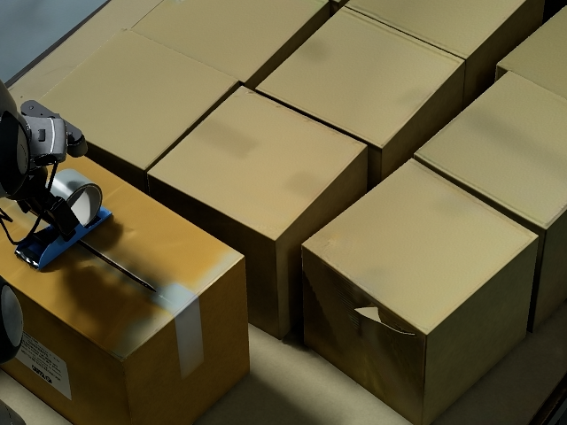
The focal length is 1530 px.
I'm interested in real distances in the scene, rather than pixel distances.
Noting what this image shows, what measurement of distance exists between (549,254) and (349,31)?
558 mm

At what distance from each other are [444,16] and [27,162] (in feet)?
3.089

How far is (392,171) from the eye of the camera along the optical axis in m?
2.544

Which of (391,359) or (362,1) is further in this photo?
(362,1)

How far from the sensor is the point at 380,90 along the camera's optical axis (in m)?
2.563

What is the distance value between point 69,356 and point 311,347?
16.93 inches

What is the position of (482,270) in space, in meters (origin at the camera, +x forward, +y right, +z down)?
(2.290, 0.297, 0.087)

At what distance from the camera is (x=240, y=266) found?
2.283 metres

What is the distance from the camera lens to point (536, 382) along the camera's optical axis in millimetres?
2450

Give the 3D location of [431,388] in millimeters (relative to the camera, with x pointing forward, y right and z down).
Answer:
(2326, 224, 267)

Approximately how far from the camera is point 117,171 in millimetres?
2501

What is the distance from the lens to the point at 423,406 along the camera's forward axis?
7.693 ft

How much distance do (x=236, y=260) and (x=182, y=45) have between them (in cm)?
54.3

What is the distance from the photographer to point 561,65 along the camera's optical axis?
8.481 ft

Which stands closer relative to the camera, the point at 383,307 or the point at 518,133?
the point at 383,307

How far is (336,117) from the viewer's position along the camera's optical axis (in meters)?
2.523

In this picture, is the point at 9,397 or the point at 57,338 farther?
the point at 9,397
